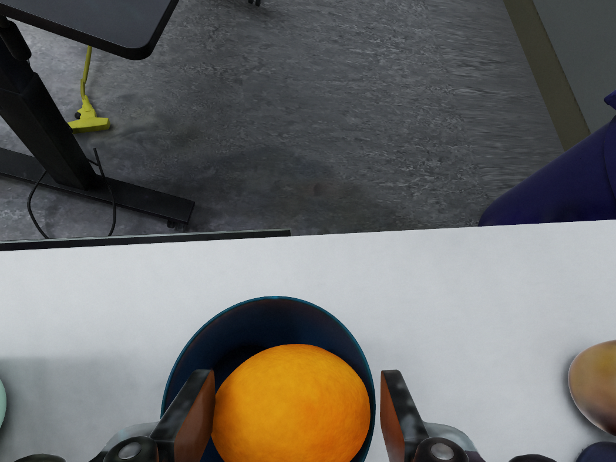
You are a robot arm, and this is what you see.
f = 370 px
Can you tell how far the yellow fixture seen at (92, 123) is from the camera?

112.8 centimetres

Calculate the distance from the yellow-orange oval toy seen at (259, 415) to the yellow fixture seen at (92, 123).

124.6 centimetres

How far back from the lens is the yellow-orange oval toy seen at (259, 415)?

12.2 centimetres

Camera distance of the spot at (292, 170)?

128.0 centimetres

